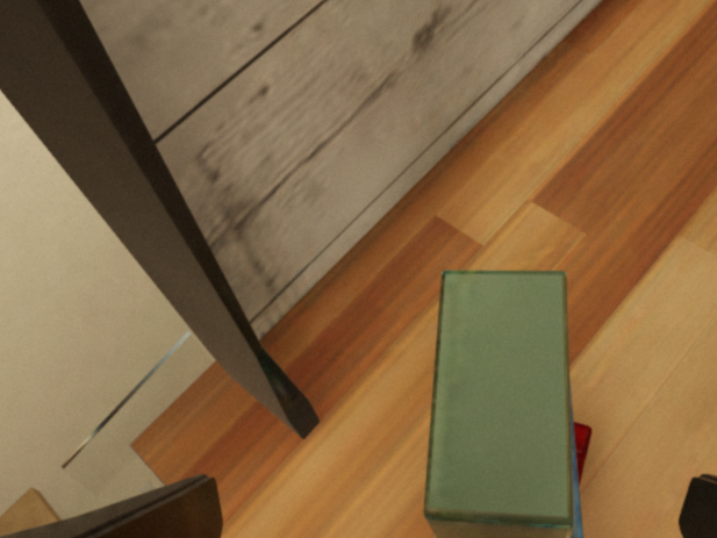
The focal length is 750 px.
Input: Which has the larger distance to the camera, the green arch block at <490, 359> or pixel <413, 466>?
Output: Pixel <413, 466>.
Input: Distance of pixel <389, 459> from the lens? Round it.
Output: 28 cm.
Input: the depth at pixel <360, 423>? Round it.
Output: 29 cm.
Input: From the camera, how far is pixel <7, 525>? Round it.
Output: 87 cm.
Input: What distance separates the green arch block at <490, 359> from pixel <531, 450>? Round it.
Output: 2 cm.
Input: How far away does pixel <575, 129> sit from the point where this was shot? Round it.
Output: 35 cm.
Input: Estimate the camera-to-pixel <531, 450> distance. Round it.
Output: 16 cm.
